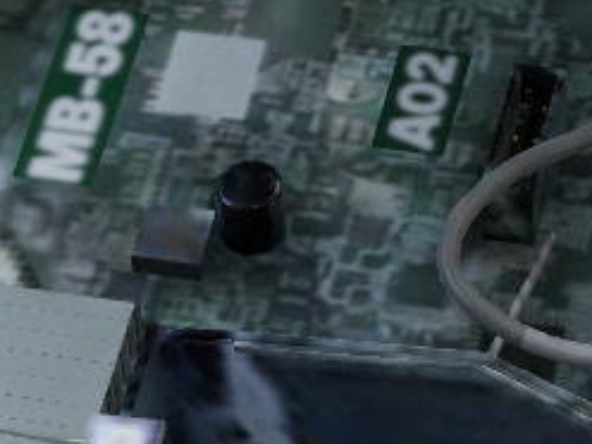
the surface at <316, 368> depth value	18 inches
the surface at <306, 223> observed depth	25 inches
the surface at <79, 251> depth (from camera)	25 inches
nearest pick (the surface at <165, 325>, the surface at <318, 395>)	the surface at <318, 395>
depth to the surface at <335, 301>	25 inches
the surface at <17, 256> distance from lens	25 inches
